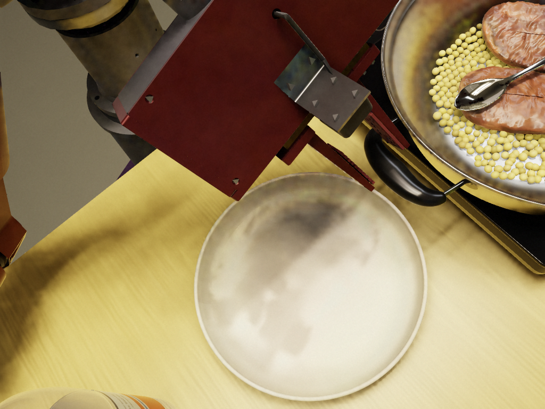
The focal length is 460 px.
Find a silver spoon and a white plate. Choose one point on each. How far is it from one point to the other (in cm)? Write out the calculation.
Silver spoon: pixel (488, 90), depth ≈ 41.1 cm
White plate: pixel (332, 262), depth ≈ 44.5 cm
Gap in the image plane ≈ 20.8 cm
Depth gap = 44.5 − 41.1 = 3.4 cm
Distance = √(gap in the image plane² + depth gap²) = √(20.8² + 3.4²) = 21.1 cm
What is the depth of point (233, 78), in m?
0.243
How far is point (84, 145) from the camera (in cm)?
151.2
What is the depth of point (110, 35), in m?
0.462
